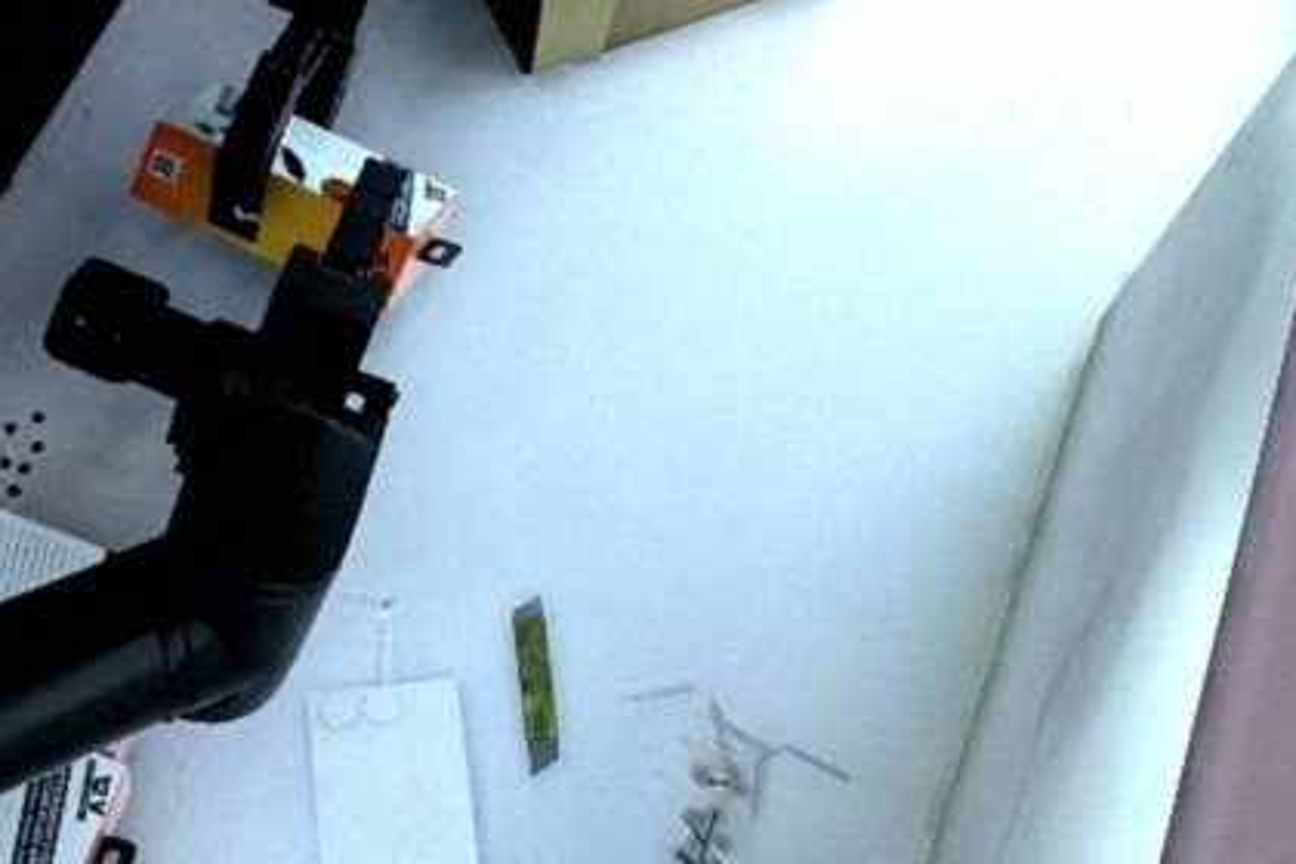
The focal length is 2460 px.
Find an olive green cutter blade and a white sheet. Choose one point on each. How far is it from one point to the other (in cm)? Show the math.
Olive green cutter blade: at (529, 677), depth ≈ 137.0 cm
White sheet: at (365, 779), depth ≈ 132.6 cm
Gap across the image ≈ 9.7 cm
Depth gap = 137.0 - 132.6 = 4.4 cm
Total distance = √(gap across the image² + depth gap²) = √(9.7² + 4.4²) = 10.7 cm
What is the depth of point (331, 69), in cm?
147.7
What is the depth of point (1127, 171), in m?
1.630
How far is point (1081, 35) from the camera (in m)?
1.683
